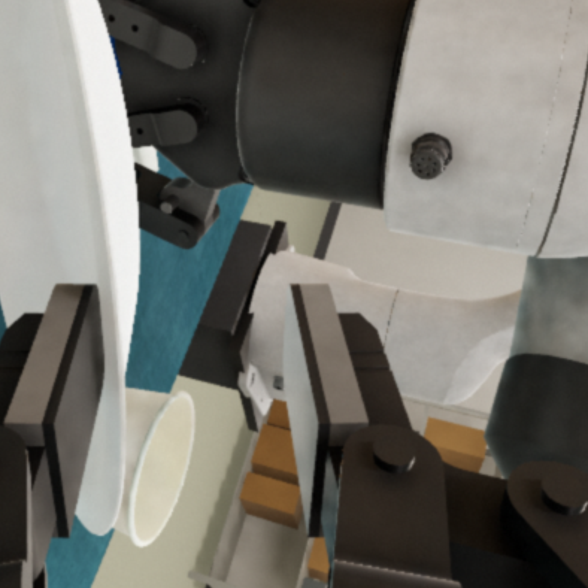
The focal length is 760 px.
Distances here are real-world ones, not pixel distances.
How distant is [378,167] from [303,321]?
0.386ft

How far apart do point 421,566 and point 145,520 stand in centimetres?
32.2

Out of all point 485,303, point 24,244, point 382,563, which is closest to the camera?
point 382,563

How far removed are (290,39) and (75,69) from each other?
0.122m

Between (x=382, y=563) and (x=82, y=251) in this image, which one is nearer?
(x=382, y=563)

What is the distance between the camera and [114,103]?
0.462 ft

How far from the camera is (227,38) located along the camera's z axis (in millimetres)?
244

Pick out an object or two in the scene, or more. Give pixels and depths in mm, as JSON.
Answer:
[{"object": "white round plate", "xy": [39, 152], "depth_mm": 245}]

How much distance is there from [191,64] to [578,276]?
15.6 centimetres

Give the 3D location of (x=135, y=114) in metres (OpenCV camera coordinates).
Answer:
(-0.057, -0.065, 0.263)

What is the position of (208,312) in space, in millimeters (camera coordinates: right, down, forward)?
(-90, 19, 778)

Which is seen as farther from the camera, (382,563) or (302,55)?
(302,55)

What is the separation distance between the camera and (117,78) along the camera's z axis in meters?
0.150

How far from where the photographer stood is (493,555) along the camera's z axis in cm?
9.1

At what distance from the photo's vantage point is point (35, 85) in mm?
228

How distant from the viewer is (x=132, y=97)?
265 millimetres

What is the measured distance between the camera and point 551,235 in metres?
0.222

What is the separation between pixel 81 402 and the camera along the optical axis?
116mm
